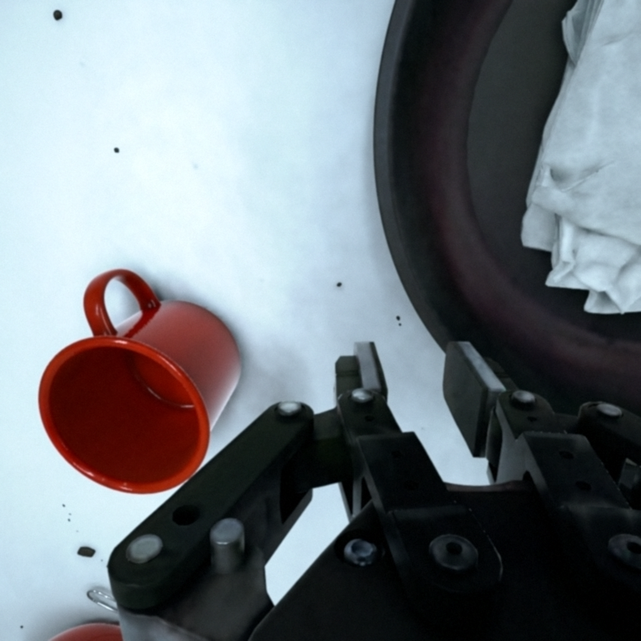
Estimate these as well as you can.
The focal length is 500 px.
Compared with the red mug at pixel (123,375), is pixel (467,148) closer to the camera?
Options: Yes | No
Yes

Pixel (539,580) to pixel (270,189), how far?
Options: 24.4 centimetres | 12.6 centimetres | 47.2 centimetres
24.4 centimetres

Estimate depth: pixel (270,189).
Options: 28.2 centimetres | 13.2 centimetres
28.2 centimetres

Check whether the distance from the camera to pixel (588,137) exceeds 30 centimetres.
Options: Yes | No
No

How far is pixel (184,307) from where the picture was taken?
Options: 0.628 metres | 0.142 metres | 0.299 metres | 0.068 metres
0.299 metres

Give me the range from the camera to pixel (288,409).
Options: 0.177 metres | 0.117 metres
0.117 metres

